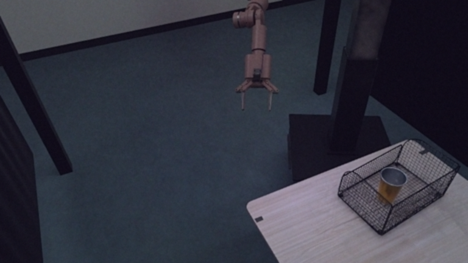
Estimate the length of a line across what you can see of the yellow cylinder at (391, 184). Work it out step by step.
Actual size ≈ 7.8 cm
Edges: (380, 176), (400, 190)
Size in the image = √((400 - 380)² + (190 - 176)²) = 24 px
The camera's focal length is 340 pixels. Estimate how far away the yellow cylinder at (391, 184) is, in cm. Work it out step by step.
Depth = focal length × actual size / size in the image = 340 × 7.8 / 24 = 110.5 cm
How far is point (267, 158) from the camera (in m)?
2.343
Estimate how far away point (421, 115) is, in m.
2.423
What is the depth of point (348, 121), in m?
1.759
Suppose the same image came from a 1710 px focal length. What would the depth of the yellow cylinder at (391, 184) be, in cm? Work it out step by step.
Depth = focal length × actual size / size in the image = 1710 × 7.8 / 24 = 555.8 cm
